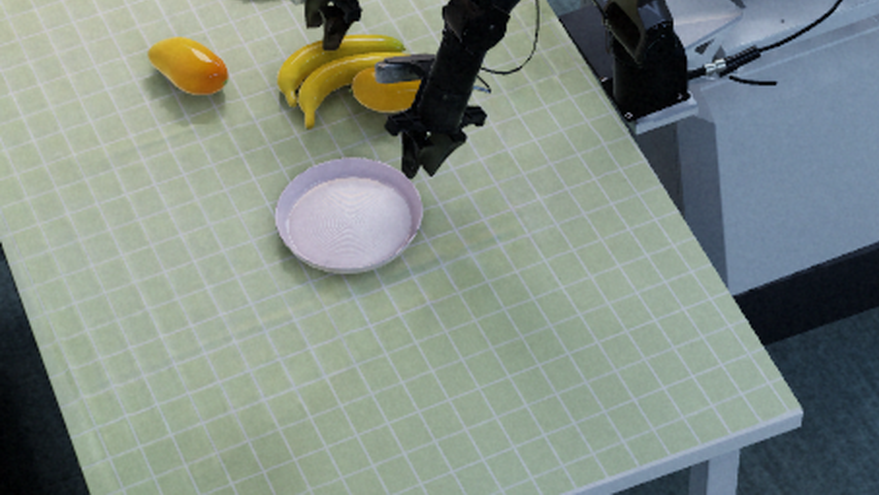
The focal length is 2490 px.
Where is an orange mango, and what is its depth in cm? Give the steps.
Pixel: (189, 76)
Edge pixels: (172, 83), (205, 46)
Span in the image = √((205 − 172)² + (83 − 46)²) = 50 px
Physical span ≈ 6.4 cm
Distance = focal length × physical span ÷ span in the image = 2490 × 6.4 ÷ 50 = 318.7 cm
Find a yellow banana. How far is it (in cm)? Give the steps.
Pixel: (293, 65)
Edge pixels: (278, 87), (381, 35)
Span in the image = √((381 − 278)² + (87 − 35)²) = 115 px
Physical span ≈ 15.8 cm
Distance = focal length × physical span ÷ span in the image = 2490 × 15.8 ÷ 115 = 342.1 cm
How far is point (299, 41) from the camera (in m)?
3.37
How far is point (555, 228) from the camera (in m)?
3.12
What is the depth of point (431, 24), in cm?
339.4
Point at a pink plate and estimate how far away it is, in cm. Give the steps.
Pixel: (344, 202)
Edge pixels: (275, 215), (422, 215)
Span in the image = 422 − 275 = 147 px
Physical span ≈ 18.5 cm
Distance = focal length × physical span ÷ span in the image = 2490 × 18.5 ÷ 147 = 313.4 cm
